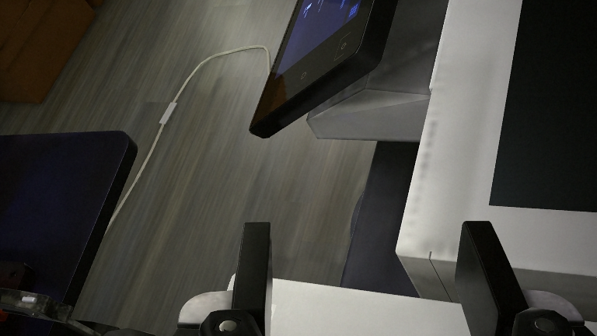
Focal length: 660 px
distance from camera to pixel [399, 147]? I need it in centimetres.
Roughly 67.7 centimetres.

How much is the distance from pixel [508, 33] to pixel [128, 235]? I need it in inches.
Looks like 62.3 inches.

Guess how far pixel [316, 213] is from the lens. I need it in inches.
66.6 inches.

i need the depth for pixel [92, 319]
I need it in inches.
69.7 inches or so.

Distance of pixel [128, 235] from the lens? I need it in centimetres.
Pixel [128, 235] sits about 188.8 centimetres away.

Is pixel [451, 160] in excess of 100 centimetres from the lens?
no

